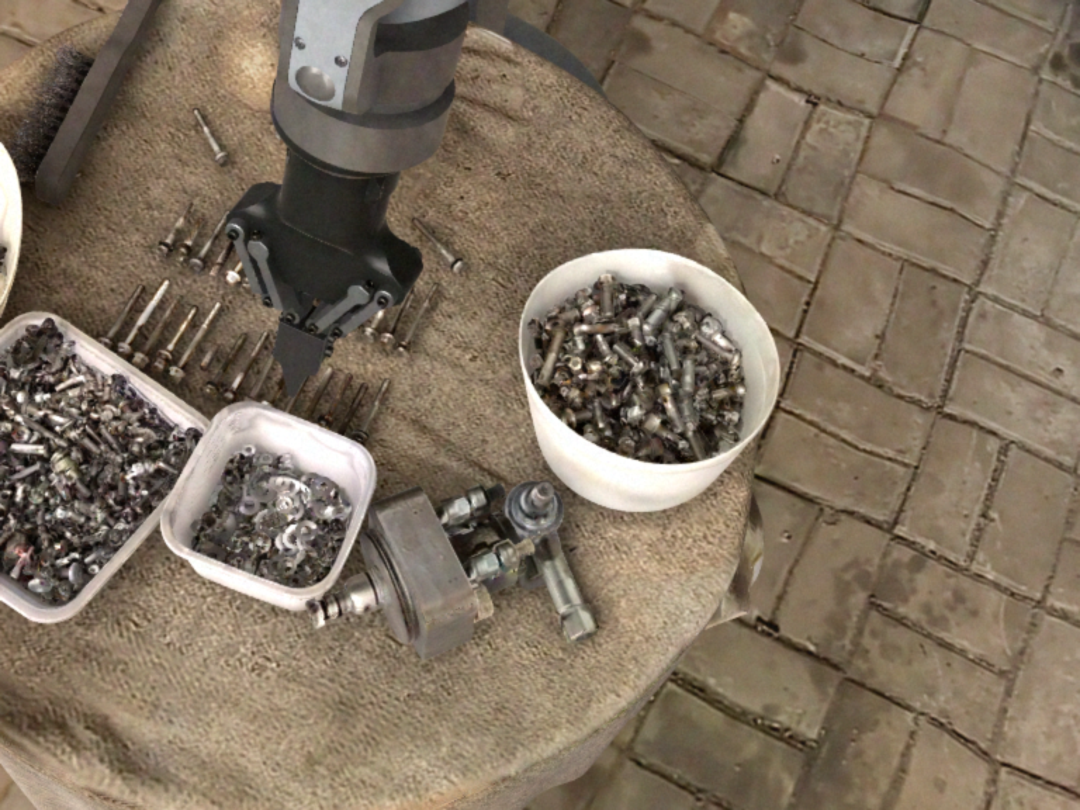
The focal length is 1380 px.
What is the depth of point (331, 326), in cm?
67.8
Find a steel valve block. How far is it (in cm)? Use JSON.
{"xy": [445, 577], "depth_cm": 75.2}
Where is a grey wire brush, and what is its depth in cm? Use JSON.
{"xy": [86, 97], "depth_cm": 88.7}
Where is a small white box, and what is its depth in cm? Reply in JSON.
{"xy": [331, 456], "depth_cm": 79.6}
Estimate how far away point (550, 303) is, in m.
0.835
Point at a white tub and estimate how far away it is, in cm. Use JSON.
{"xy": [578, 467], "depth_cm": 81.5}
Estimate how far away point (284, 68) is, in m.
0.524
